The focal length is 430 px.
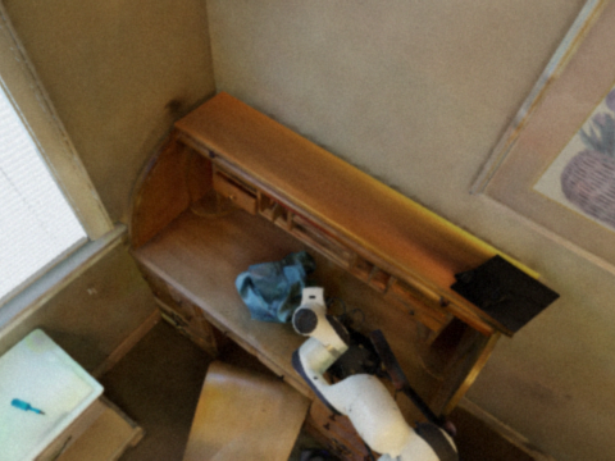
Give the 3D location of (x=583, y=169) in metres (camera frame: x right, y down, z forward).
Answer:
(0.657, -0.145, 0.996)

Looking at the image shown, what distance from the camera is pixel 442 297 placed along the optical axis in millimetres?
1217

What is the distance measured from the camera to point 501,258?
125.9 centimetres

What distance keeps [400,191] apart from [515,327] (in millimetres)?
563

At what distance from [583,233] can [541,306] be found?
228 millimetres

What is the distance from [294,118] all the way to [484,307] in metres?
0.898

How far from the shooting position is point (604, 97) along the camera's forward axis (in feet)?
2.842

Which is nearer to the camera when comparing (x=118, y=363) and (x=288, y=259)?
(x=288, y=259)

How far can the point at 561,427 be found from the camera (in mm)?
1790

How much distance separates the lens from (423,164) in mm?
1316

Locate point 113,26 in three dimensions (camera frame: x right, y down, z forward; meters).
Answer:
(-0.531, -0.561, 1.216)

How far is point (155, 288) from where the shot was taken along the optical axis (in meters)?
1.884

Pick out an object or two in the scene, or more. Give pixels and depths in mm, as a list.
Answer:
- wooden furniture (142, 268): 1734 mm
- blue cloth (278, 300): 1522 mm
- nightstand (28, 433): 1375 mm

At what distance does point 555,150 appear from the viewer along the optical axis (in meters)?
1.005

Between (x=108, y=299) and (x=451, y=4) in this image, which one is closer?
(x=451, y=4)

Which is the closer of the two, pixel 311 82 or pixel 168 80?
pixel 311 82

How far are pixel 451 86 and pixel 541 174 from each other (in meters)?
0.321

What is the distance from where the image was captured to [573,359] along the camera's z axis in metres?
1.473
